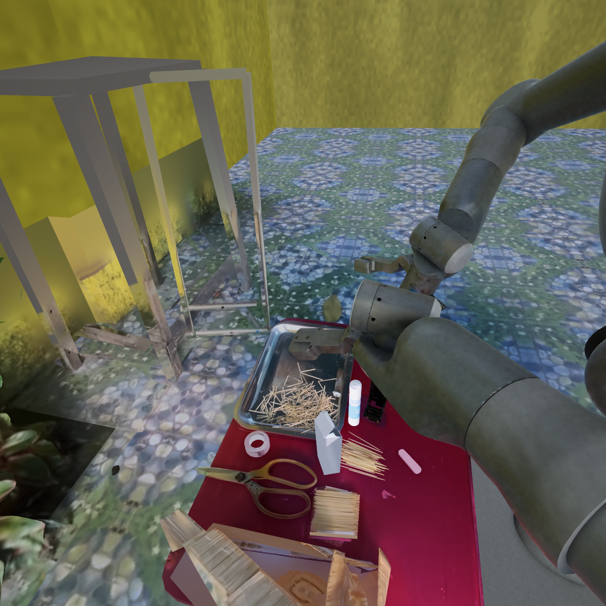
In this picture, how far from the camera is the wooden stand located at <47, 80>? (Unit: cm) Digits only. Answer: 76.5
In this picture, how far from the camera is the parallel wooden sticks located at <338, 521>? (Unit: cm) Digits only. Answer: 57.4
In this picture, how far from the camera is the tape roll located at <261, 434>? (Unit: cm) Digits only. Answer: 69.9
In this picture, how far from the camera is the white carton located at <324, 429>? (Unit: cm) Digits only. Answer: 60.3
